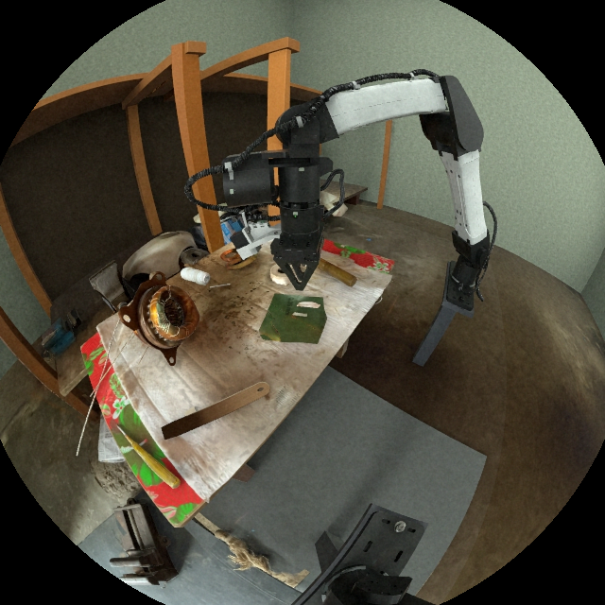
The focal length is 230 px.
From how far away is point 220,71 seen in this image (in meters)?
0.467

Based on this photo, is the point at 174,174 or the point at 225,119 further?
the point at 225,119

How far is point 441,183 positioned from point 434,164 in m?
0.177

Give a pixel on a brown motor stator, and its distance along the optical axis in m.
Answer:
[161,317], 0.275 m

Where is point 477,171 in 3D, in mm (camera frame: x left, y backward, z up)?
(-300, -264, 224)

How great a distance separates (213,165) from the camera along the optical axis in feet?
3.626

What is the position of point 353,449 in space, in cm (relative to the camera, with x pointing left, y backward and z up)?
(-12.9, -49.1, -37.5)

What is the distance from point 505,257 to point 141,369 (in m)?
2.232

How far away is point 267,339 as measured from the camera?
0.358 m

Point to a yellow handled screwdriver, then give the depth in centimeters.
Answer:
(157, 469), 18.4 centimeters

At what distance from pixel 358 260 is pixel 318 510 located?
24.40 inches

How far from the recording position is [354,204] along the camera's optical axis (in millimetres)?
1902

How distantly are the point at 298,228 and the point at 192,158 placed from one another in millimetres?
452

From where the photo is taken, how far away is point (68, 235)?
0.583 meters

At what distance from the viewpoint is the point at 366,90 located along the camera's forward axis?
0.187 meters

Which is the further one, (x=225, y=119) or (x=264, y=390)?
(x=225, y=119)

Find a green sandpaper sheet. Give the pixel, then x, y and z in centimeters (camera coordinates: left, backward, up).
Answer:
(294, 331), at (1.3, -37.2, -4.7)

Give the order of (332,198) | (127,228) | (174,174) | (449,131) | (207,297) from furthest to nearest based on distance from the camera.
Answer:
(332,198)
(174,174)
(127,228)
(207,297)
(449,131)

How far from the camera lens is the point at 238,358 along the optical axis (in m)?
0.333

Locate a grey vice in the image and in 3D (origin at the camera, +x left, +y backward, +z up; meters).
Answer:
(144, 507), at (0.399, -0.307, -0.516)

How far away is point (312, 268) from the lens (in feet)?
1.102

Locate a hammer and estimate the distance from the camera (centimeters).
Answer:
(344,278), 45.6 centimeters
